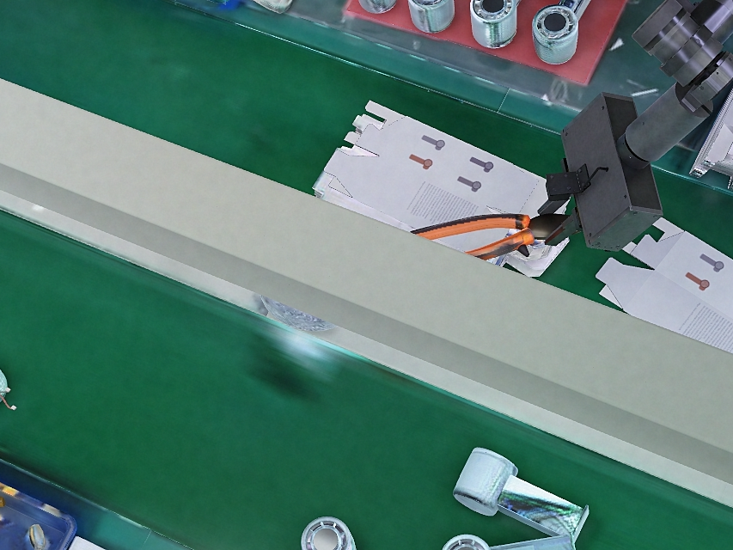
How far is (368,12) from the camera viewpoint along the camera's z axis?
2139 mm

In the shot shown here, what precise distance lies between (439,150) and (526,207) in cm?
13.6

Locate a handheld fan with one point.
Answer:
(547, 26)

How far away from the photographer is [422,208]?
191.7 cm

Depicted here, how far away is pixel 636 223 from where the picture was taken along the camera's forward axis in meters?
1.655

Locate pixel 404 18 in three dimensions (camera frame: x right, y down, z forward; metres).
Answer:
(0.052, -0.353, 2.127)

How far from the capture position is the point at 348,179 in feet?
6.393

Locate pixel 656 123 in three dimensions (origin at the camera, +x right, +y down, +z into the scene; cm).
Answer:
(30.0, -15.7, 160.5)

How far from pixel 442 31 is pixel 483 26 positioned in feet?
0.281

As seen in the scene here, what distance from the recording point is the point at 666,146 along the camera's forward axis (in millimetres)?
1621

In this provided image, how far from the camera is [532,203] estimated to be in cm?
190.0

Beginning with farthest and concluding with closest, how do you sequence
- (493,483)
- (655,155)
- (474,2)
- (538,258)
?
(474,2), (538,258), (493,483), (655,155)

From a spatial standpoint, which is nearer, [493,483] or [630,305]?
[493,483]

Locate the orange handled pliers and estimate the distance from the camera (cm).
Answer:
(530, 231), 178.9 cm

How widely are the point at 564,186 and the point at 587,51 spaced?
16.43 inches

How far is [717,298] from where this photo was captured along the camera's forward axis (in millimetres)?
1893

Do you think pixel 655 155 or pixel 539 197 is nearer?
pixel 655 155

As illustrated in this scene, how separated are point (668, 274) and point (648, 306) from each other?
4.9 centimetres

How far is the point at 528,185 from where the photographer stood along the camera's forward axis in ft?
6.267
